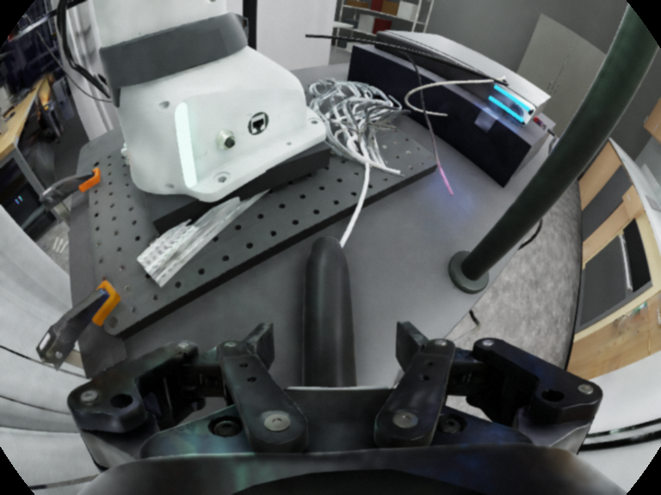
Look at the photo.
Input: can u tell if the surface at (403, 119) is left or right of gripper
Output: right
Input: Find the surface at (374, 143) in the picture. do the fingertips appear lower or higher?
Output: lower
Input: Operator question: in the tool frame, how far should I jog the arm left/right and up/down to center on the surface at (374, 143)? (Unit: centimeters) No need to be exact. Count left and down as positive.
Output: -6, -19
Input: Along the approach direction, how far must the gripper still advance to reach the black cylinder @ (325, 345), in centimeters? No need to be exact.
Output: 3
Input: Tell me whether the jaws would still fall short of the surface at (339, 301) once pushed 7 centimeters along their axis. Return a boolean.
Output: false
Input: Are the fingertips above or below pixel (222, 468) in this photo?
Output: above
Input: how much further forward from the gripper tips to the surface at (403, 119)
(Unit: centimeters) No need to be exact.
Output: 30
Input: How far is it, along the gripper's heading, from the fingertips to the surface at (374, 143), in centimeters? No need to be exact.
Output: 18
